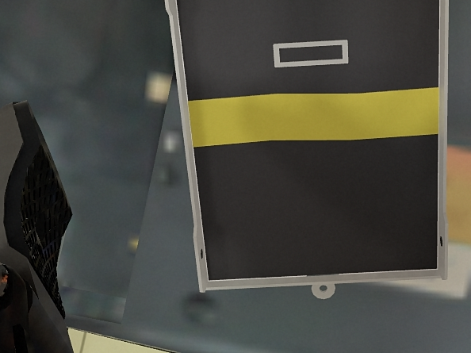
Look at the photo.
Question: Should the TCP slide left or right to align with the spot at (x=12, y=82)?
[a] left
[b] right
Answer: a

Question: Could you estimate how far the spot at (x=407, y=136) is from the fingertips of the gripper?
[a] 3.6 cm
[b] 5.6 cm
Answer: b

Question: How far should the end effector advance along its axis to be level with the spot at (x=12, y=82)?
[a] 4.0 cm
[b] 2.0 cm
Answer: a

